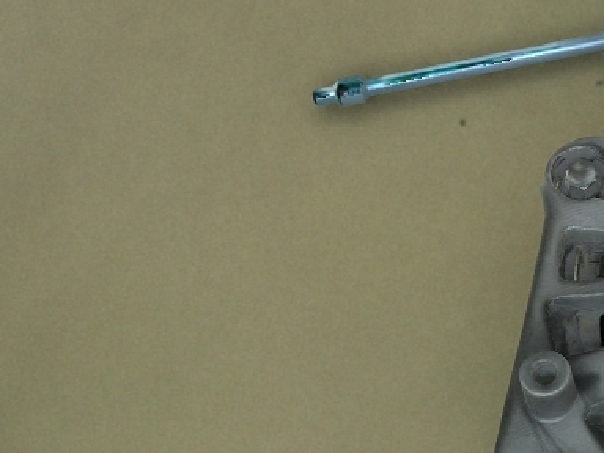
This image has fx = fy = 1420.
From the thin silver bar at 349,95, how far is pixel 136,98 (cm)? Tell me briefly.
Measured point to point, the thin silver bar at 349,95 and pixel 136,98 are 8.6 centimetres apart.

What's the distance to the thin silver bar at 349,95 from the camera position (cm)? Tell me briefly.
Measured from the camera, the thin silver bar at 349,95 is 50.8 centimetres away.

I want to know how far pixel 136,335 is from the camera. Use cm. Tell me briefly.
In camera coordinates, pixel 136,335 has a depth of 49.2 centimetres.

